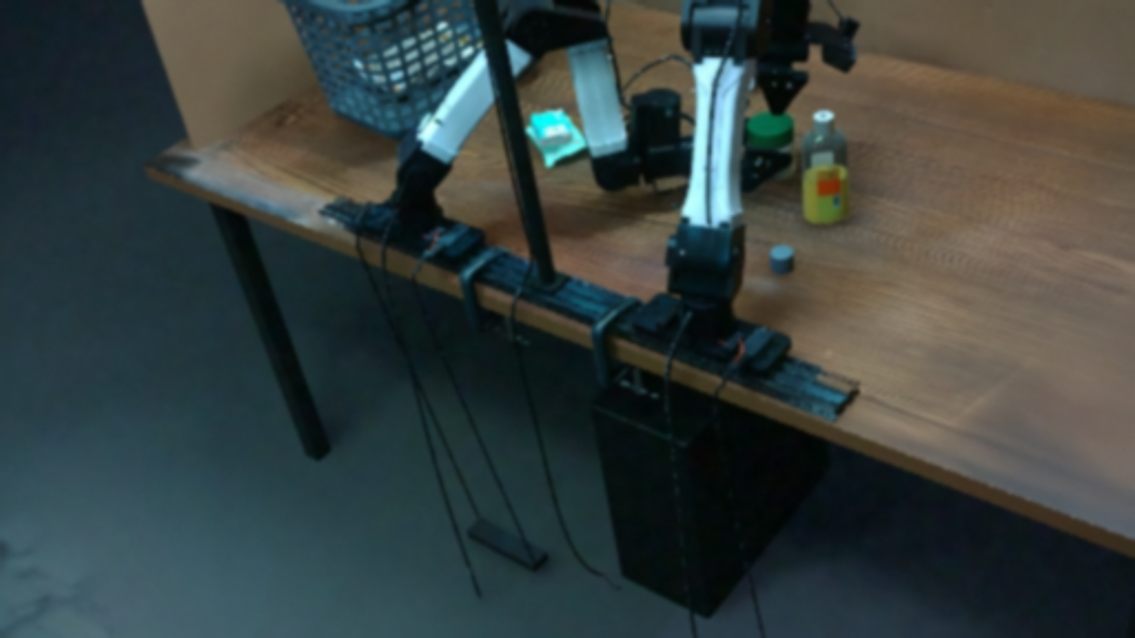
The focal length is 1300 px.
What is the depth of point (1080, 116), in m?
1.920
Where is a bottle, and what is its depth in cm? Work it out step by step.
Position in the image: (834, 173)
Opposite edges: (802, 167), (846, 167)
Size in pixels = 846 − 802 = 44 px
Real size ≈ 5.8 cm
Distance = focal length × real size / size in pixels = 1300 × 5.8 / 44 = 171.4 cm
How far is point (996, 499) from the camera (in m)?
1.398
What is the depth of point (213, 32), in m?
2.189
